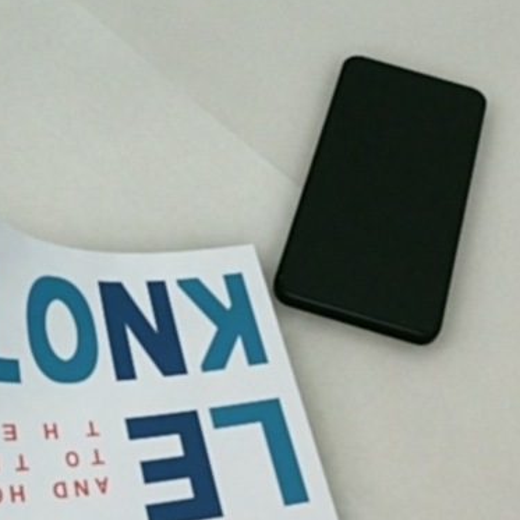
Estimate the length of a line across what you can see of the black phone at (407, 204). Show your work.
Actual size ≈ 7.1 cm
Edges: (306, 174), (462, 221)
Size in pixels = √((462 − 306)² + (221 − 174)²) = 163 px
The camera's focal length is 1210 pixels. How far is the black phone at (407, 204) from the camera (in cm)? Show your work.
Distance from the camera = focal length × actual size ÷ size in pixels = 1210 × 7.1 ÷ 163 = 52.7 cm
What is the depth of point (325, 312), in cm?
49.7
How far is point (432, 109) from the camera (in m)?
0.570
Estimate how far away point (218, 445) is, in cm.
44.4
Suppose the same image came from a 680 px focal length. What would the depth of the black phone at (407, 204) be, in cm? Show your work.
Distance from the camera = focal length × actual size ÷ size in pixels = 680 × 7.1 ÷ 163 = 29.6 cm
